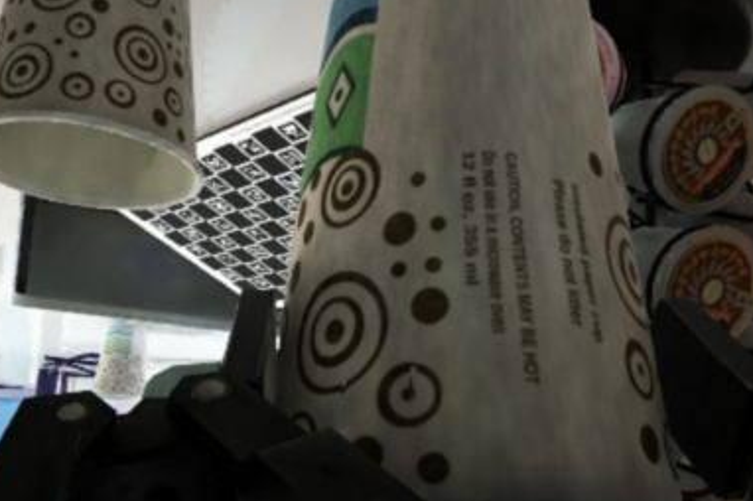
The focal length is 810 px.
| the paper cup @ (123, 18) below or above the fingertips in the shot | Above |
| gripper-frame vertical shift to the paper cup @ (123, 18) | Up by 49 mm |
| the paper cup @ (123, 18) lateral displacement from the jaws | Left by 95 mm |
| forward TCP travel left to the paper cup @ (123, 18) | 148 mm |
